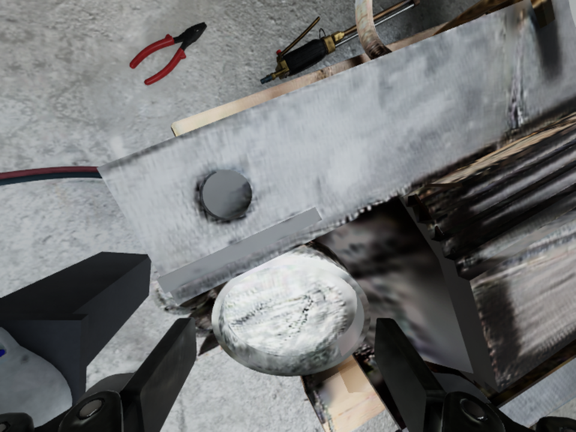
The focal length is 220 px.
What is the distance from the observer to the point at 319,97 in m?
0.06

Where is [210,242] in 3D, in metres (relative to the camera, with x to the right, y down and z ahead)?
(-0.022, 0.007, 0.061)

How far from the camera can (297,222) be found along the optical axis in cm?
6.5

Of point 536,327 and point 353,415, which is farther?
point 353,415

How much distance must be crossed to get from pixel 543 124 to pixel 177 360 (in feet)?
0.52

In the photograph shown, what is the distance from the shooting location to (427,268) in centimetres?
8.1

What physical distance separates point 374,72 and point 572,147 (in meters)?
0.09

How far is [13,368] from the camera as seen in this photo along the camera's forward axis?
212 mm

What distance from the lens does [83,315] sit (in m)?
0.24

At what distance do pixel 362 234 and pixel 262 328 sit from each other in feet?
0.23

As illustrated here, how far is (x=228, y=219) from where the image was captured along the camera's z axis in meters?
0.06

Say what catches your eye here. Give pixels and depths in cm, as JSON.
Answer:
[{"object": "blowtorch", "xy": [294, 66], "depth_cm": 55.6}, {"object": "red handled pliers", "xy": [190, 32], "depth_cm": 52.6}]

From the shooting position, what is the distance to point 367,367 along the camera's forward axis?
0.391ft

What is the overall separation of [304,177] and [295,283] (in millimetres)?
57

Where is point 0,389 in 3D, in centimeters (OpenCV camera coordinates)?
(-26.1, 15.7, 19.8)

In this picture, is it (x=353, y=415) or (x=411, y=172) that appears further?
(x=353, y=415)

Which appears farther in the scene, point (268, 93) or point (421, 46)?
point (268, 93)

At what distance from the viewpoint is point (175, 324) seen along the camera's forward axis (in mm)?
92
